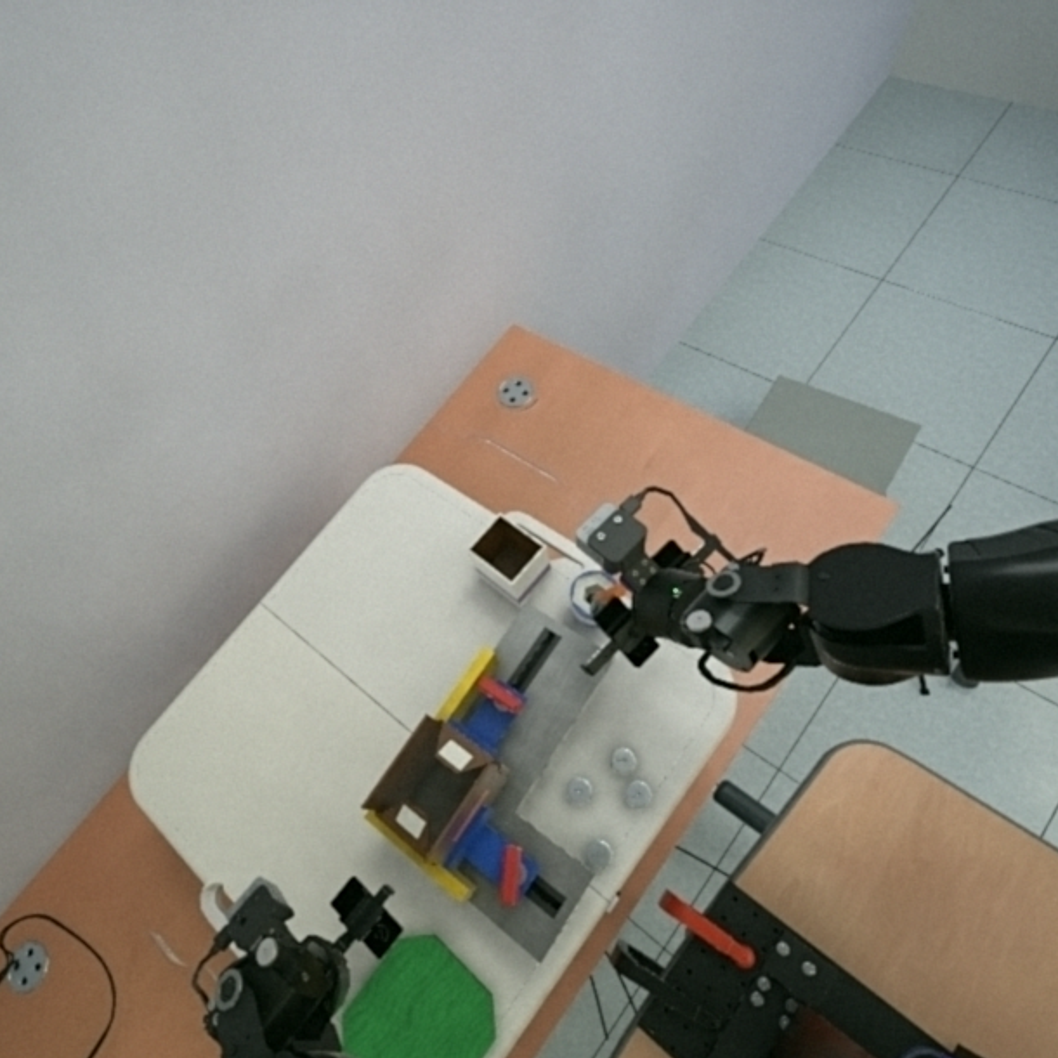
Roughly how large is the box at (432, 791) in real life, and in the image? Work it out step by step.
Physical span ≈ 9.9 cm
Edges: (399, 837), (471, 741)
Span in pixels = √((471 - 399)² + (837 - 741)²) = 120 px
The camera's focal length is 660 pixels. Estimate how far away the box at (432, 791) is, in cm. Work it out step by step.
Distance = focal length × physical span / span in pixels = 660 × 9.9 / 120 = 54.5 cm
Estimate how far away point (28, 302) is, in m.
0.573
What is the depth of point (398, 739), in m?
0.720
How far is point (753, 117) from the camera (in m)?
1.543
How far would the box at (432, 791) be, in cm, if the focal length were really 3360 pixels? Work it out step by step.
Distance = focal length × physical span / span in pixels = 3360 × 9.9 / 120 = 277.2 cm
